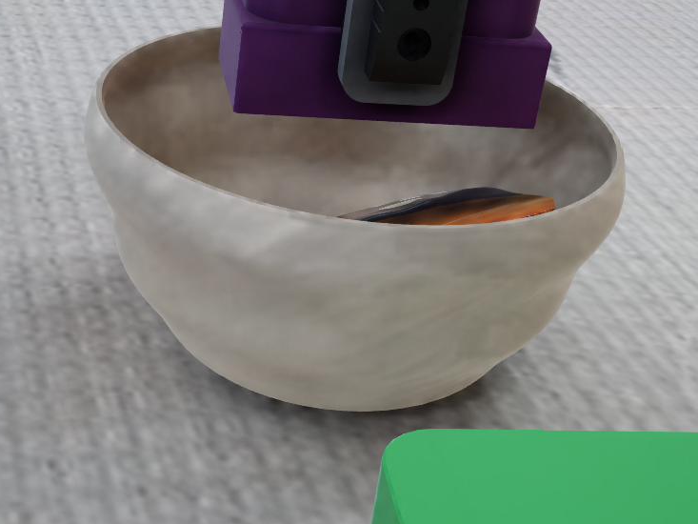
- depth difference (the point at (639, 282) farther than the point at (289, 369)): 10 cm
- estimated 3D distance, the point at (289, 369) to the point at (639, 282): 14 cm
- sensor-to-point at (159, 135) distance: 32 cm
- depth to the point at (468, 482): 18 cm
